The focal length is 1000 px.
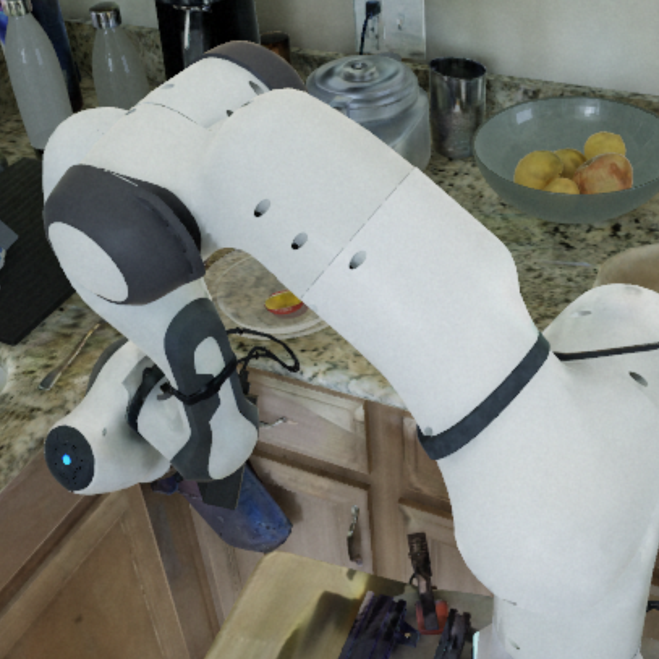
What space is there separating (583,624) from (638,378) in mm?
181

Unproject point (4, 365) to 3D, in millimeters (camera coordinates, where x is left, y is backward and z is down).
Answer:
(426, -1315, 47)

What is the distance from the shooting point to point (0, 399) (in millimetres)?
1243

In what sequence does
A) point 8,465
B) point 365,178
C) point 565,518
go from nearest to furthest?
point 565,518 → point 365,178 → point 8,465

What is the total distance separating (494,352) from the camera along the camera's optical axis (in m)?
0.574

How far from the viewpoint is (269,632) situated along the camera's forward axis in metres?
0.999

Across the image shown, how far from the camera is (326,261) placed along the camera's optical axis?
1.929 ft

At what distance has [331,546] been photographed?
4.925 ft

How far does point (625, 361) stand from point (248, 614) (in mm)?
553

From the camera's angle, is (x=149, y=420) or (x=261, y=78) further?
(x=149, y=420)

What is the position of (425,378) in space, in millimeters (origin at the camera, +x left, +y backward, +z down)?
(-57, -592, 29)

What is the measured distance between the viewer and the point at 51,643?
4.484 feet

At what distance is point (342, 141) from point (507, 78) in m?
1.092

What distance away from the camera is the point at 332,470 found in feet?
4.625

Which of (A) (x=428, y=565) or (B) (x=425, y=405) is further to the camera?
(A) (x=428, y=565)

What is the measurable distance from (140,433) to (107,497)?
421 millimetres

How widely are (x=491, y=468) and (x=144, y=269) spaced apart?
0.248 metres

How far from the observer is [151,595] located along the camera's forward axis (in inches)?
61.79

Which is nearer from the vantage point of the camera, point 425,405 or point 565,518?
point 565,518

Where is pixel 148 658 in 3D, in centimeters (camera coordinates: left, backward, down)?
(29.3, -161.9, 53.2)

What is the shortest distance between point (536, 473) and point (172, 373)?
0.419 m

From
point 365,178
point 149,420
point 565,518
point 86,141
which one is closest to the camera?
point 565,518

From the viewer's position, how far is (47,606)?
1.341 m
